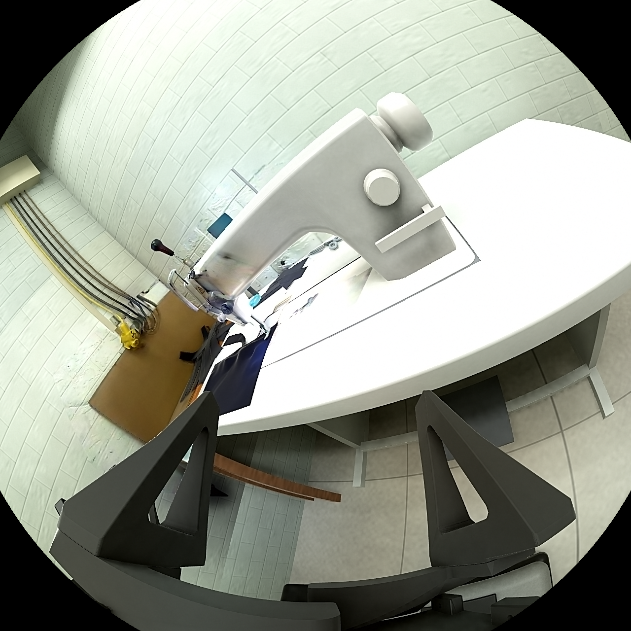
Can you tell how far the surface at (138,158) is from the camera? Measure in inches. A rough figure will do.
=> ~23 inches
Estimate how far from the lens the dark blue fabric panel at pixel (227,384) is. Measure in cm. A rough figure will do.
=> ~53 centimetres
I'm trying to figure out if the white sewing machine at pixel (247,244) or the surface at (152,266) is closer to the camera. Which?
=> the white sewing machine at pixel (247,244)
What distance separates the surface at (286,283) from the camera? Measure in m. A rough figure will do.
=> ~0.69 metres
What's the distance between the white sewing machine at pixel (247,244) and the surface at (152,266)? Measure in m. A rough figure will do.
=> ~0.83 metres
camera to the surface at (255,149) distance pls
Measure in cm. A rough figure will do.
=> ~56 centimetres
